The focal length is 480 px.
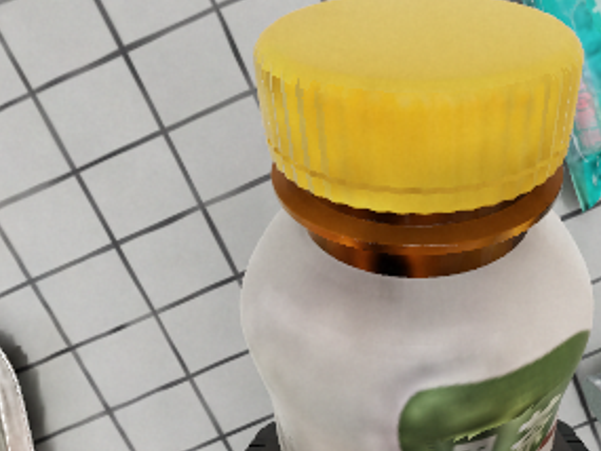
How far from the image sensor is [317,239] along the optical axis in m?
0.069

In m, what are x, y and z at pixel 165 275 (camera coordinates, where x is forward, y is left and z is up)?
(0.268, 0.063, -0.028)

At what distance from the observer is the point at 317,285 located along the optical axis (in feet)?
0.220

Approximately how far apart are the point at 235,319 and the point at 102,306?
67 mm

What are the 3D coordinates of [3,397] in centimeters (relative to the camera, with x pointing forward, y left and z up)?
(27.0, 13.8, -8.7)

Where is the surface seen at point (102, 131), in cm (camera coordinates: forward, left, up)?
(26.7, 8.7, 4.1)

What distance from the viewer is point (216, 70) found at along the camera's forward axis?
253mm

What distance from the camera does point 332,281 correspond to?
6.6 cm

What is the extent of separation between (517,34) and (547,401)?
0.050 m

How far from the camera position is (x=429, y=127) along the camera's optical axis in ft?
0.152

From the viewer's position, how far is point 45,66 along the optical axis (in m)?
0.269

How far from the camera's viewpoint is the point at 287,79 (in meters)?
0.053

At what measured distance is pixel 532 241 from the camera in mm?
64

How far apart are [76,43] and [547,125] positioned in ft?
0.845

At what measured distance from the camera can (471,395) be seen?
0.058 metres
